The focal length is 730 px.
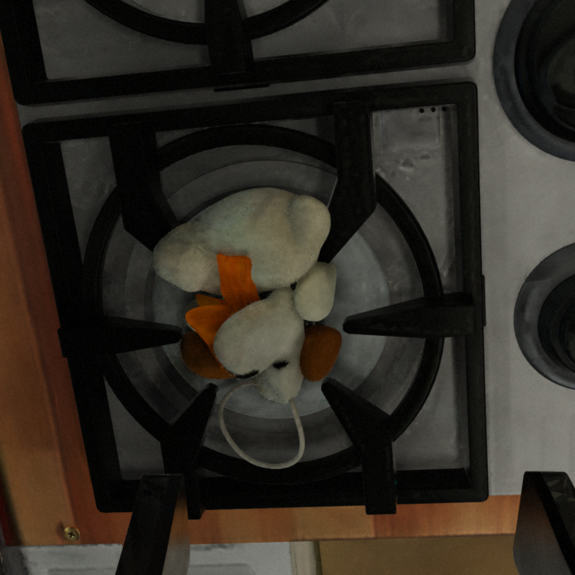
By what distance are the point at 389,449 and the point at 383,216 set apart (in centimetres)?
7.4

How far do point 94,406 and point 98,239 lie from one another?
59 millimetres

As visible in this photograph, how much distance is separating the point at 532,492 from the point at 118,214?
152 mm

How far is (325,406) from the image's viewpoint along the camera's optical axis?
25.0cm

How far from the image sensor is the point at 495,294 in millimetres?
233

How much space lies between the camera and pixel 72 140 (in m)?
0.226

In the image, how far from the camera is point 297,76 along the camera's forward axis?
20.9 centimetres

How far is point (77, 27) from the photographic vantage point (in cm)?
22.2

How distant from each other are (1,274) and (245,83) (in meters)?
0.120

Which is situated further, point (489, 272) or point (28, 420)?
point (28, 420)

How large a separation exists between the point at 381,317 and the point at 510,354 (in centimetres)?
5.1

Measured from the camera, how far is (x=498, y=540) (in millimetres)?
376

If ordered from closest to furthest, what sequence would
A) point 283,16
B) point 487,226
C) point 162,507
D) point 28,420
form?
point 162,507 < point 283,16 < point 487,226 < point 28,420

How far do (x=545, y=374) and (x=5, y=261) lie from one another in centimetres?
19.3

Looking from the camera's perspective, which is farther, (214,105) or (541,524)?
(214,105)

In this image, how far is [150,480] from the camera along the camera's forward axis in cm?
12.9

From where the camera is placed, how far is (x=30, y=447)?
0.288m

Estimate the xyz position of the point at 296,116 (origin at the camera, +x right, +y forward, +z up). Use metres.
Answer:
(0.003, 0.212, 0.050)

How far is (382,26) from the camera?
0.213m

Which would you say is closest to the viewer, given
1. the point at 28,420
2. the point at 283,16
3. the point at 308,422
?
the point at 283,16

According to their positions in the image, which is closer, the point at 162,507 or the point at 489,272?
the point at 162,507

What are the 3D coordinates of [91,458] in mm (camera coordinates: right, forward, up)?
(-68, 255, -60)

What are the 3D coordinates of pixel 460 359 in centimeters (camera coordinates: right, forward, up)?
(5.7, 23.8, -2.4)
